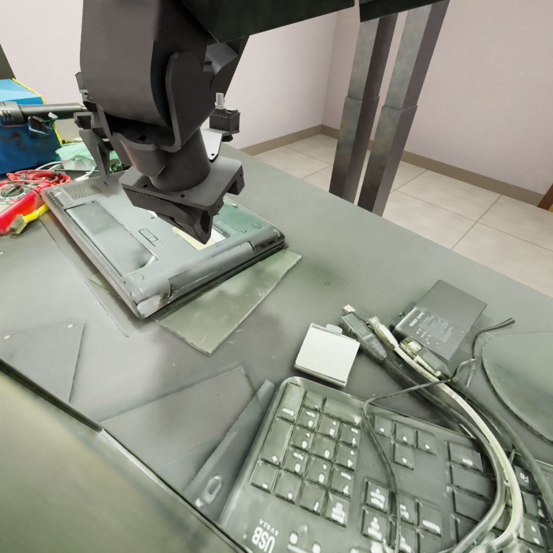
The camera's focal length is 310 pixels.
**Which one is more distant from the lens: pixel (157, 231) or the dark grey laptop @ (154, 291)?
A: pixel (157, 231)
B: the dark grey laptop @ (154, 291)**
A

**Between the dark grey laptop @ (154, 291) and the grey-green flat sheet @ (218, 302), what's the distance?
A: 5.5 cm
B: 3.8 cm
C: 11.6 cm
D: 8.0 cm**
D

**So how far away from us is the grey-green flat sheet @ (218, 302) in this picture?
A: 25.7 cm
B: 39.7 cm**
B

